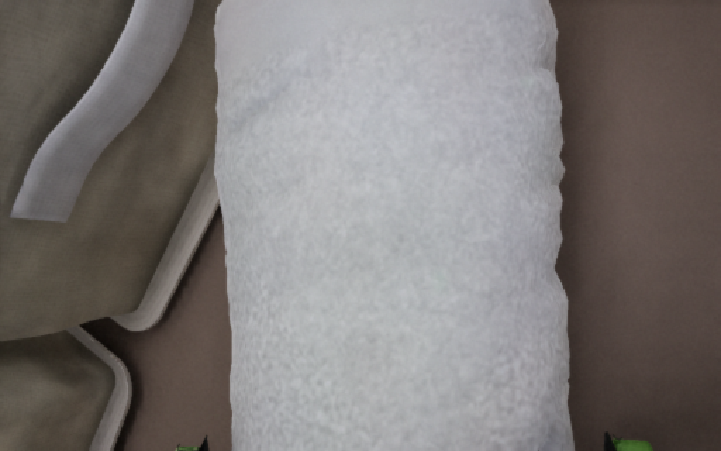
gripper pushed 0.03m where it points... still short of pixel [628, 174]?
yes

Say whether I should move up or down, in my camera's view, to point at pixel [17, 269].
up

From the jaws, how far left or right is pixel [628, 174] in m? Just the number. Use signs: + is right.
+0.061

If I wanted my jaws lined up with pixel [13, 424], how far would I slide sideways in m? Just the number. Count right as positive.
-0.125

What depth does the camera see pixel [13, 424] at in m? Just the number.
0.212

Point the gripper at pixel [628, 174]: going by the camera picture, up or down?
up

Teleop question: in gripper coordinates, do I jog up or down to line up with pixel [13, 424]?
down

